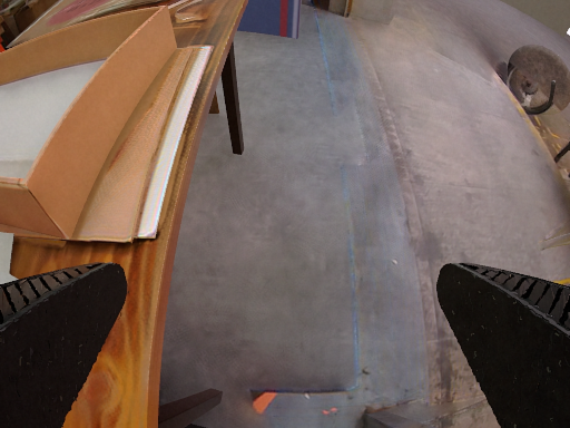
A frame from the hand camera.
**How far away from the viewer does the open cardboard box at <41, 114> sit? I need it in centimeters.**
around 23.7 cm

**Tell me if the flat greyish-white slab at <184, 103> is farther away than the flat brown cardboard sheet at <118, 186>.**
yep

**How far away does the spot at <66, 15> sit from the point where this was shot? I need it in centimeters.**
around 45.6 cm

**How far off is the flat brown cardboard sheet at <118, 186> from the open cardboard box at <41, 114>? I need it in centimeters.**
around 19.7 cm

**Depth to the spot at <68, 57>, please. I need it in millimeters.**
around 286 mm

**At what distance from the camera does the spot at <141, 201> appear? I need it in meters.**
around 0.188 m

